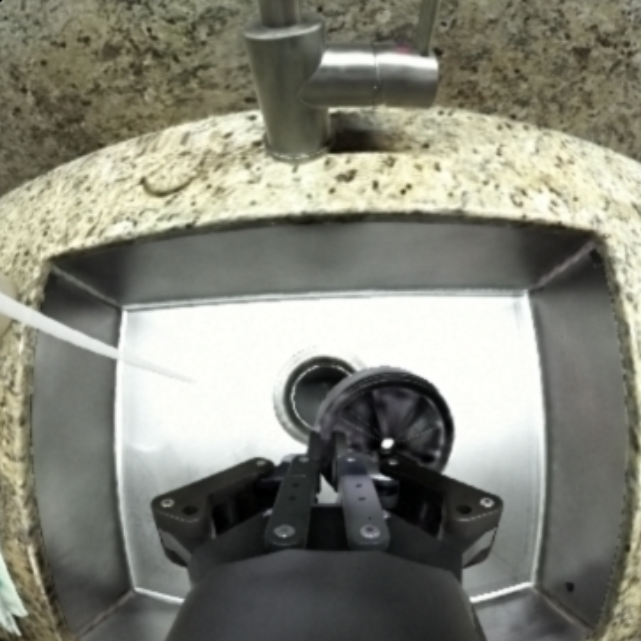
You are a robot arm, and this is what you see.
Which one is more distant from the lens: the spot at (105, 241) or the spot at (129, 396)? spot at (129, 396)
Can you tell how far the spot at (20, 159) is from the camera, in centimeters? 22.2
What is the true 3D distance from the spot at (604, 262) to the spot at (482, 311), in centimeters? 16.1
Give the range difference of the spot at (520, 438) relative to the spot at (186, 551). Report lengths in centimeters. 22.4
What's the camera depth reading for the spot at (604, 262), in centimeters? 20.6
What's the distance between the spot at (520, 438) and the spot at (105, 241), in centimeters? 46.3
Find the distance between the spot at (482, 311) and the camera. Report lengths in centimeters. 34.9
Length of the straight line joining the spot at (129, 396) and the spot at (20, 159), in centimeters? 32.3
